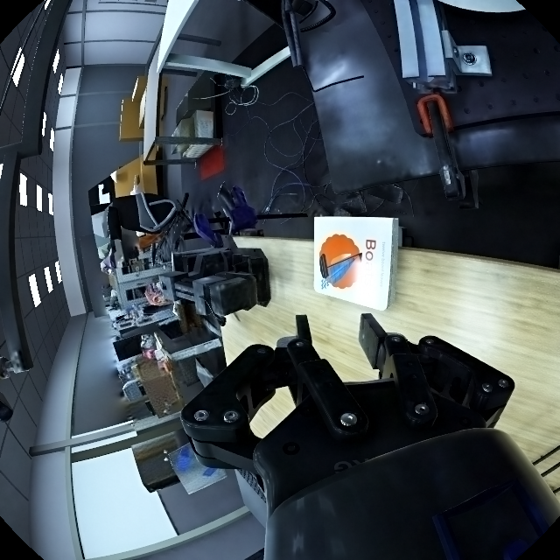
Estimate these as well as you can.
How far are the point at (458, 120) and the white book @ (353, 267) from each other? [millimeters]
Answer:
Roughly 189mm.
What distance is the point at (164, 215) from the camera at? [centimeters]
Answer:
Roughly 159.2cm.
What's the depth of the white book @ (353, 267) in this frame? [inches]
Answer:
Roughly 9.9in.
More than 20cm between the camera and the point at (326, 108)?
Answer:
Yes.
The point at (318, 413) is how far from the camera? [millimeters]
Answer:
Roughly 77mm.
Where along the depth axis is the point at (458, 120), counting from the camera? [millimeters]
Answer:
Roughly 164mm.
